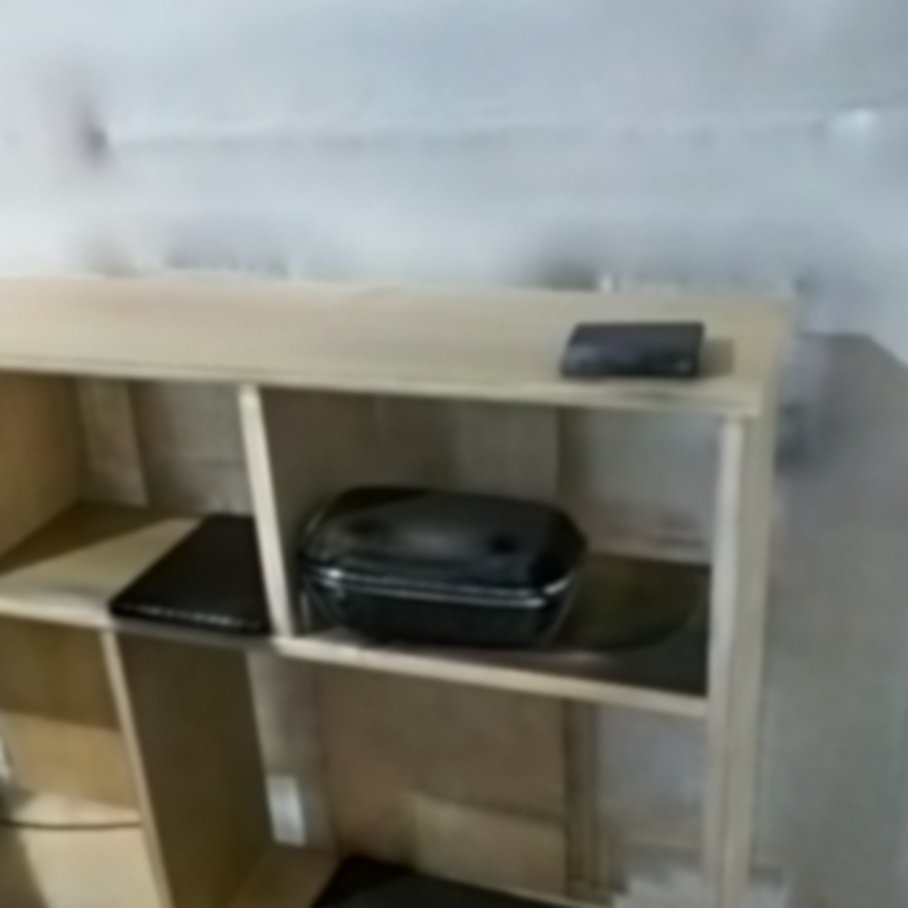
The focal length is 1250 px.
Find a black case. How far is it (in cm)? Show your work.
Location: (419, 566)
Edges: (296, 553), (577, 582)
Size in the image = sqrt((577 - 296)^2 + (582 - 553)^2) = 282 px
True size ≈ 25.4 cm
Distance from the camera = focal length * true size / size in the image = 1250 * 25.4 / 282 = 112.6 cm
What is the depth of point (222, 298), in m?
1.227
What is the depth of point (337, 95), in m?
1.208
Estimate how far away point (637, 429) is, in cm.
124.7
